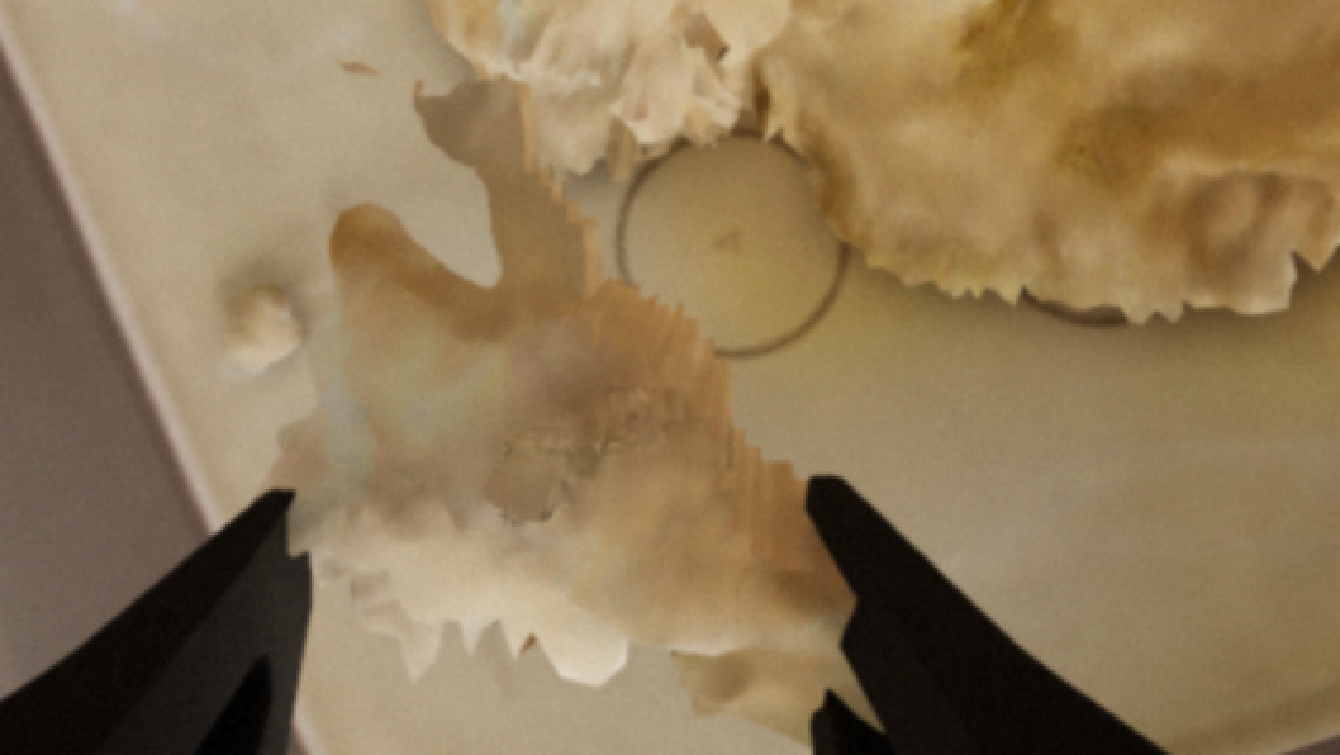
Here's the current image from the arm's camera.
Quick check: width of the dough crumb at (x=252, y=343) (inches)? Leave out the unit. 0.7
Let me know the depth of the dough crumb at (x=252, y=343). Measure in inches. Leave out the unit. 9.4
